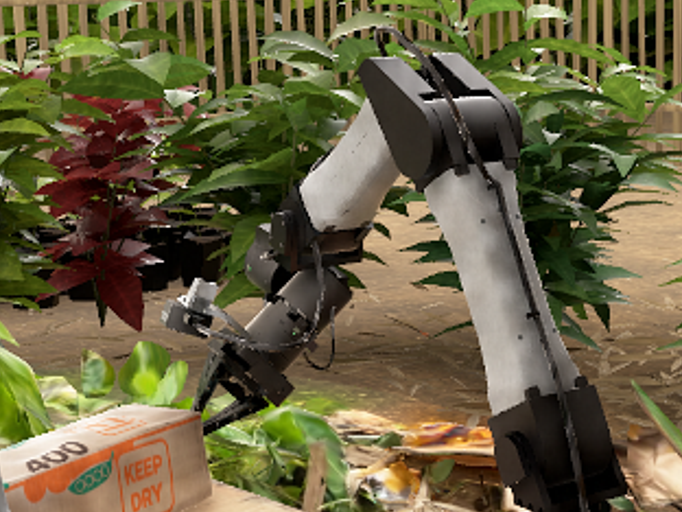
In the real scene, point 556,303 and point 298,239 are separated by 1.21 m, point to point.
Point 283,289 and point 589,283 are 1.28 m apart.
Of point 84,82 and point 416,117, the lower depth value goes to point 416,117.
